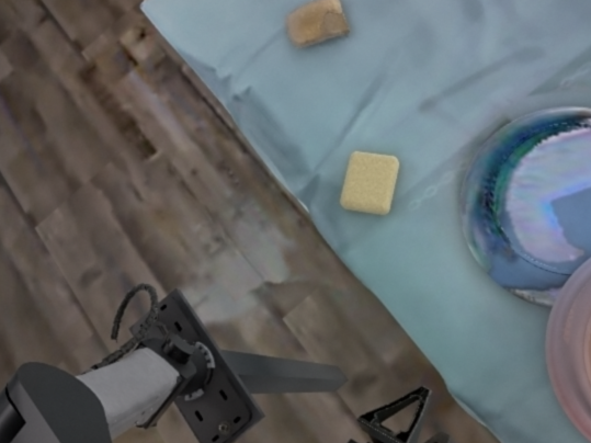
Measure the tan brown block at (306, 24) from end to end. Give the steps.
Real span ~ 8.5 cm
Edges: (287, 31), (343, 12)
Span in the image = sqrt((343 - 287)**2 + (31 - 12)**2) = 59 px
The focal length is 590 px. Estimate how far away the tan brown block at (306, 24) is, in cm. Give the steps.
Depth = focal length * real span / span in the image = 590 * 8.5 / 59 = 85.0 cm
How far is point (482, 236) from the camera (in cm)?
68.9
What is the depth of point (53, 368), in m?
0.40
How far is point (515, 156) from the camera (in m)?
0.70
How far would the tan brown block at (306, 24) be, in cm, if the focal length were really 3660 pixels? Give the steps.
Depth = focal length * real span / span in the image = 3660 * 8.5 / 59 = 527.3 cm
